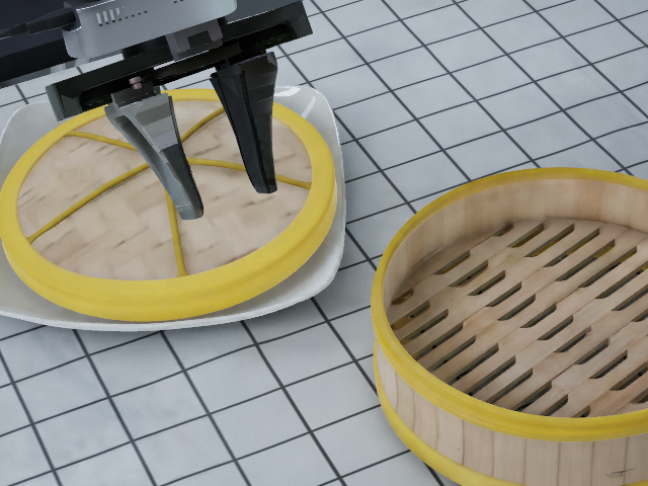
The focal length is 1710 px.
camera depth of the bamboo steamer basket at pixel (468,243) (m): 1.058
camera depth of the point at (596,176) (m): 1.041
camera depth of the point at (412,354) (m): 0.986
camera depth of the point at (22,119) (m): 1.186
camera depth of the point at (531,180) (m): 1.050
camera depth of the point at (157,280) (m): 1.031
